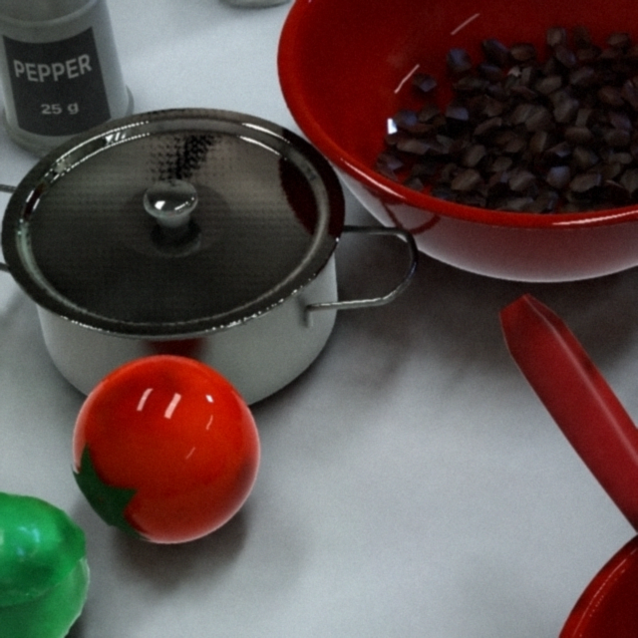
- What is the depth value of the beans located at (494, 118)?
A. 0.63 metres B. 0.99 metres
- A
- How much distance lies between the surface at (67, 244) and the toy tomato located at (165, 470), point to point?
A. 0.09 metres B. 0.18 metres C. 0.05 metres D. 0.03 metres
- A
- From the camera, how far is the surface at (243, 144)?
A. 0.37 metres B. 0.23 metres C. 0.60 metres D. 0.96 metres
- C
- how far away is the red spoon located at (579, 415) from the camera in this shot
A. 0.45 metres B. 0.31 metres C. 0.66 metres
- A
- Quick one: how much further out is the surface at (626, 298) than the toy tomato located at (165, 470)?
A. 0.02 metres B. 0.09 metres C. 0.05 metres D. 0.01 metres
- B
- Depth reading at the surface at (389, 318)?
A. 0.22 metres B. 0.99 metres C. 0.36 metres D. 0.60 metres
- D
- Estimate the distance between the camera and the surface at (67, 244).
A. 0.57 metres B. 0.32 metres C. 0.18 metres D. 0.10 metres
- A
